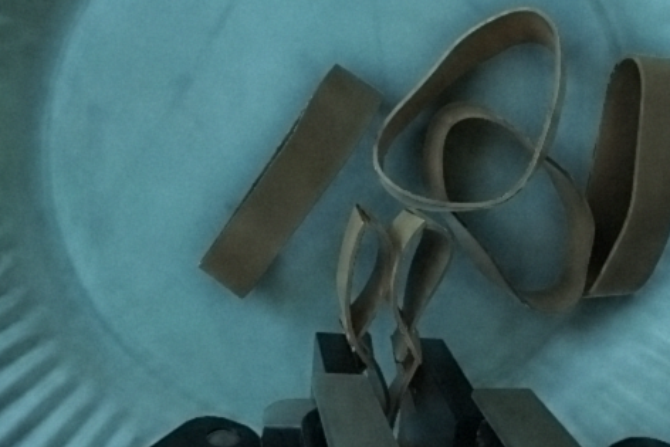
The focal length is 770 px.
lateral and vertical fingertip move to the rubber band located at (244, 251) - Left 2.9 centimeters, up 2.6 centimeters.
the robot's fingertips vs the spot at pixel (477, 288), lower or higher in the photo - Lower.
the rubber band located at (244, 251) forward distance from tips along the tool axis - 0.9 centimeters.
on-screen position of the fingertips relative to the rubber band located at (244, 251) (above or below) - Below.
